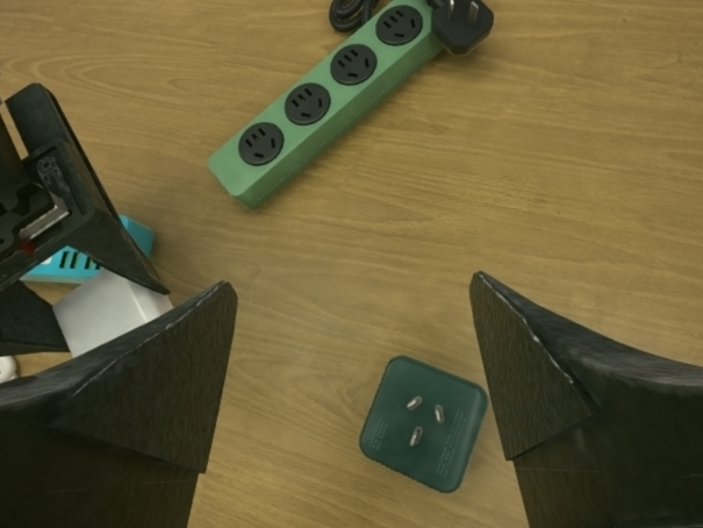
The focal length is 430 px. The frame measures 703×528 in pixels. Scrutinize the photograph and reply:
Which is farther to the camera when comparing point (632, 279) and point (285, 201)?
point (285, 201)

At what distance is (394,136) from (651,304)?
21.1 cm

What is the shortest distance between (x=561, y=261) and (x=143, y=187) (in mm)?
338

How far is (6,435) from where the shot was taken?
63 millimetres

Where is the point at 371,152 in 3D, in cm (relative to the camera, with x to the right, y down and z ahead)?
(1.6, -8.6, 33.2)

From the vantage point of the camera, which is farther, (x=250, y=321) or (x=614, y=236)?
(x=250, y=321)

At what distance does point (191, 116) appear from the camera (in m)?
0.385

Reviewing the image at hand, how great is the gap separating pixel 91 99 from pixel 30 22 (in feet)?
0.466

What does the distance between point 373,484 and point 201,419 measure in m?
0.181

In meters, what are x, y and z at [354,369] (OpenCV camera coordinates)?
(0.003, 0.072, 0.289)

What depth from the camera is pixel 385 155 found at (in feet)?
1.078

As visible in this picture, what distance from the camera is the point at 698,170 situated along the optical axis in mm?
270

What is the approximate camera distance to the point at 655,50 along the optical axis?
0.299 m

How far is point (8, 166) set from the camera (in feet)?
0.596

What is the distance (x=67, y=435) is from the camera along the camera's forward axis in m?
0.075

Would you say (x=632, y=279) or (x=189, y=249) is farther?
(x=189, y=249)

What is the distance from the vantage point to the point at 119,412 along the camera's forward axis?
0.086 meters

